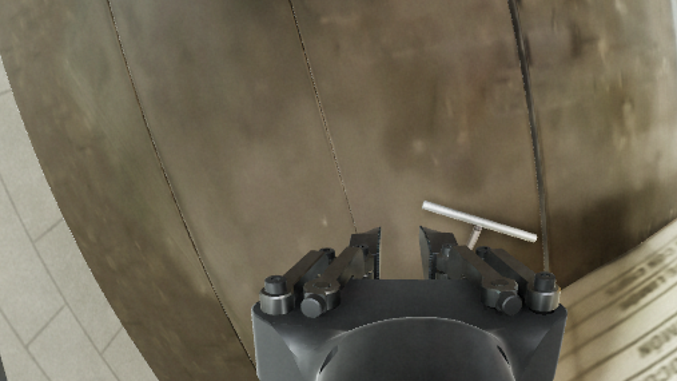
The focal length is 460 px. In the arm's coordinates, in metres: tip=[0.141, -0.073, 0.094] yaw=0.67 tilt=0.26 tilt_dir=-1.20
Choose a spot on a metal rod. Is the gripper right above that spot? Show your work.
Metal rod: pixel (532, 237)
Spot straight below the gripper: (406, 155)
Offset right in the picture ≈ 0.103 m
Offset up in the picture ≈ -0.065 m
Picture right, in the arm's axes = (cos(yaw), sin(yaw)) = (cos(0.67), sin(0.67)) = (0.784, 0.621)
Picture up, in the arm's axes = (-sin(yaw), cos(yaw)) = (-0.621, 0.784)
Move = offset right × picture right + offset up × picture up = 0.103 × (0.784, 0.621) + (-0.065) × (-0.621, 0.784) = (0.121, 0.013) m
Goal = tip + move = (0.141, -0.073) + (0.121, 0.013) = (0.262, -0.060) m
Distance to move = √(0.121² + 0.013²) = 0.122 m
Lined up (within 0.02 m)? 0.122 ≥ 0.02, so no
